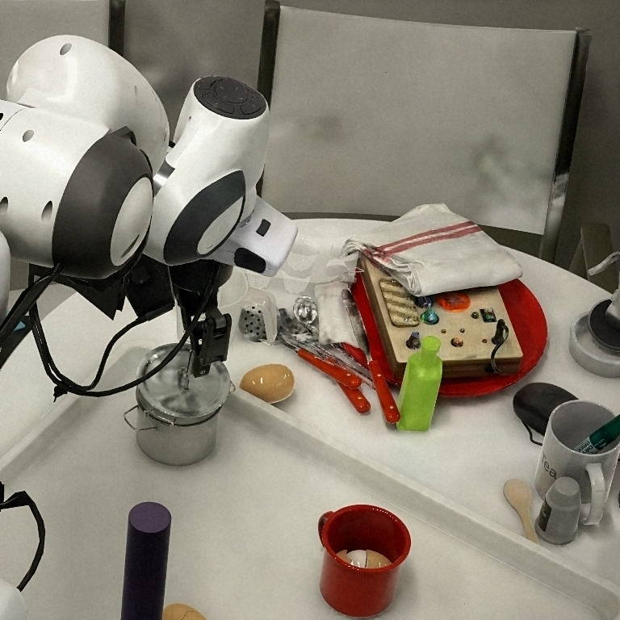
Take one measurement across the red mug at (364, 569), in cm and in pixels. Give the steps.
Physical size ≈ 11.5 cm
Endpoints: (364, 504), (364, 617)
Size in pixels = 617 - 504 = 113 px
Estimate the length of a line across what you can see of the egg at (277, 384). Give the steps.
Physical size ≈ 5.3 cm
Endpoints: (250, 370), (292, 392)
Size in pixels = √((292 - 250)² + (392 - 370)²) = 47 px
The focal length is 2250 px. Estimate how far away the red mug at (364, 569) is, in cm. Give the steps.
Distance from the camera = focal length × physical size / size in pixels = 2250 × 11.5 / 113 = 229.0 cm
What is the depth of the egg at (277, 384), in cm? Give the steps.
Distance from the camera = focal length × physical size / size in pixels = 2250 × 5.3 / 47 = 253.7 cm
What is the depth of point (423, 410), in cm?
250.9
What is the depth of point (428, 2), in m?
3.193
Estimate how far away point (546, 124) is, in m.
3.135
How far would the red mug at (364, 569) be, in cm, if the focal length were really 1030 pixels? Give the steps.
Distance from the camera = focal length × physical size / size in pixels = 1030 × 11.5 / 113 = 104.8 cm
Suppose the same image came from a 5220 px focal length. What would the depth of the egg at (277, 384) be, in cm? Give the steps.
Distance from the camera = focal length × physical size / size in pixels = 5220 × 5.3 / 47 = 588.6 cm
